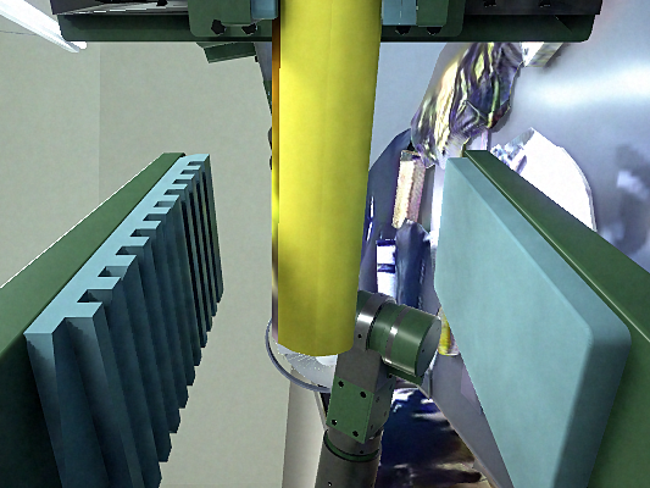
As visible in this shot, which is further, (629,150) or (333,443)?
(333,443)

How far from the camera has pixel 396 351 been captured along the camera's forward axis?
0.482m

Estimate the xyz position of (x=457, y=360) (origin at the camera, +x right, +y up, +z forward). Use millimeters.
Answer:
(211, -185, 809)

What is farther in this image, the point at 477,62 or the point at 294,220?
the point at 477,62

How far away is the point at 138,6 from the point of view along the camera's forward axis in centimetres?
13.9

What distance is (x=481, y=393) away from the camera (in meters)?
0.061

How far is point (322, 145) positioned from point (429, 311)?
2.868 feet

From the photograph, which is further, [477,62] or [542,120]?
[477,62]

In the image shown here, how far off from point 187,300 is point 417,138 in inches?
37.42

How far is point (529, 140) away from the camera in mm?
625

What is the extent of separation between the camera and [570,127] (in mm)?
559

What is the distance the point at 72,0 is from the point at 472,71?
70.9 centimetres

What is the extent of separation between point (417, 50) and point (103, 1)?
1058 millimetres

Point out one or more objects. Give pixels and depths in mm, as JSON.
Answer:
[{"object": "elongated rectangular block", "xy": [407, 195], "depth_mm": 1004}]

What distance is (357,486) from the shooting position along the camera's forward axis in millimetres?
544

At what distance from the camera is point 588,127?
528mm

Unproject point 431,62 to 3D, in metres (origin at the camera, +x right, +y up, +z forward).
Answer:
(0.211, 0.360, 1.012)

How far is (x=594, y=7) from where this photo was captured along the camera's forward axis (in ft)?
0.461
